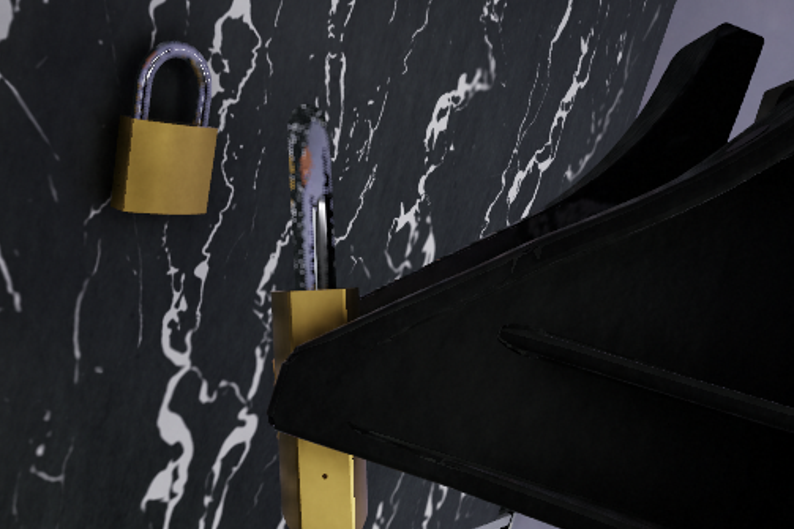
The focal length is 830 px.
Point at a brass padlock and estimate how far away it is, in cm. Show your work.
Position in the image: (144, 176)
Edge pixels: (158, 213), (177, 41)
Size in pixels = sqrt((177 - 158)^2 + (213 - 41)^2) = 173 px
Actual size: about 5.6 cm
Distance from the camera = focal length * actual size / size in pixels = 830 * 5.6 / 173 = 26.9 cm
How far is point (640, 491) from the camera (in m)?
0.122
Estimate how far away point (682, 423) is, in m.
0.121
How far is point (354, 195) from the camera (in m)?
0.385
